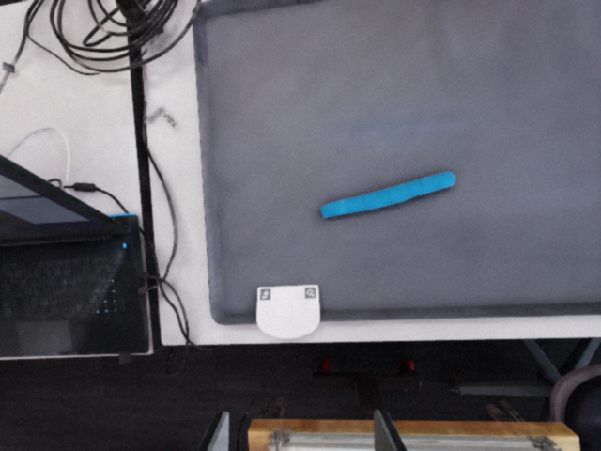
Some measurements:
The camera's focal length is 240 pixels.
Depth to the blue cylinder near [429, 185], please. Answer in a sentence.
From the viewpoint of this photo, the blue cylinder near [429, 185] is 0.429 meters away.
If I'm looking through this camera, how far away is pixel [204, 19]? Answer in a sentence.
The distance between the lens and pixel [204, 19] is 0.487 meters.
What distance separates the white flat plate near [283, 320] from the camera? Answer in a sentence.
The white flat plate near [283, 320] has a depth from the camera of 0.455 meters.
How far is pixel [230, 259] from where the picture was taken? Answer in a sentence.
The depth of pixel [230, 259] is 0.490 meters.
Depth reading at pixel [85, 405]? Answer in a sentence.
The depth of pixel [85, 405] is 1.293 meters.
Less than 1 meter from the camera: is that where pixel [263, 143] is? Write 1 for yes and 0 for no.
1
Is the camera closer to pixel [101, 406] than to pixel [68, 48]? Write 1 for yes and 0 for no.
0
